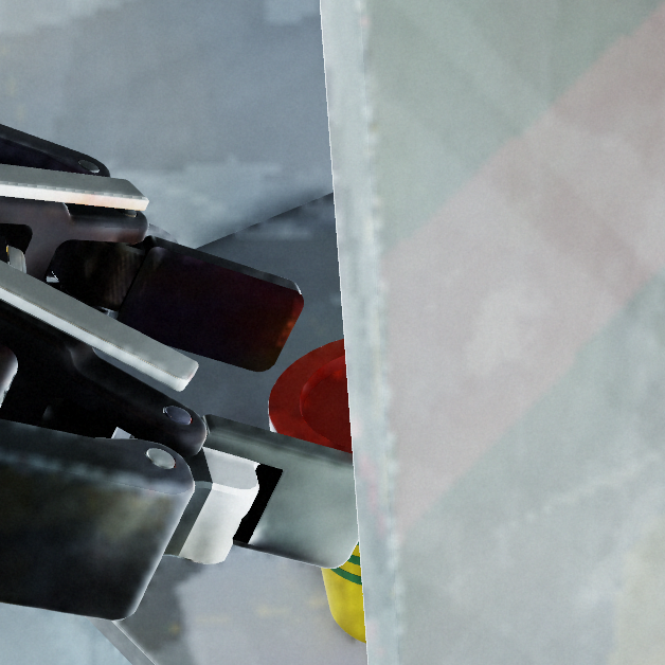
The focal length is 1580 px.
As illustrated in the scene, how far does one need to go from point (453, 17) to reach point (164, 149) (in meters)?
0.30

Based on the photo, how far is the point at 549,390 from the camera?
0.24 meters

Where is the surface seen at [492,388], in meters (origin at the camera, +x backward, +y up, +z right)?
(-0.236, -0.008, 0.024)

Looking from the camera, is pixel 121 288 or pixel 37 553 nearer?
pixel 37 553

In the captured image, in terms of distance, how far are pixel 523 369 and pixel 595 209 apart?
26 millimetres

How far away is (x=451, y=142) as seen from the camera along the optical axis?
0.21 meters

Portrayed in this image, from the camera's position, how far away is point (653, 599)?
29.0 cm

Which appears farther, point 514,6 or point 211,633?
point 211,633

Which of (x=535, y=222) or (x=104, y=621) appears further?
(x=104, y=621)

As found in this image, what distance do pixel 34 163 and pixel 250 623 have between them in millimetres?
114

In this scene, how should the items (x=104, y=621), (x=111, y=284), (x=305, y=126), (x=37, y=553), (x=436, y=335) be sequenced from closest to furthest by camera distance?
(x=436, y=335)
(x=37, y=553)
(x=111, y=284)
(x=104, y=621)
(x=305, y=126)

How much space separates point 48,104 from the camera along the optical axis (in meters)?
0.46

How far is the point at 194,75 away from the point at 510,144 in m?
0.28

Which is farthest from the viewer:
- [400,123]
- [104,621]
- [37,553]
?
[104,621]

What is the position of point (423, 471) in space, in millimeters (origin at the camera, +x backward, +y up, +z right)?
(-234, -21, 13)

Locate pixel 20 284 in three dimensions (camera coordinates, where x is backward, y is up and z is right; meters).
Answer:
(-0.273, 0.008, -0.053)

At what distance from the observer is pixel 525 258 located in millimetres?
229

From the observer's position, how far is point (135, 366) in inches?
10.60

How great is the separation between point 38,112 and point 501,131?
26.7 centimetres

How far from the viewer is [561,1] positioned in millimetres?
213

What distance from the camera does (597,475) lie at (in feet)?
0.86

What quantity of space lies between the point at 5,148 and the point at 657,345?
0.16 meters

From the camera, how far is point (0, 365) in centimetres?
27.9
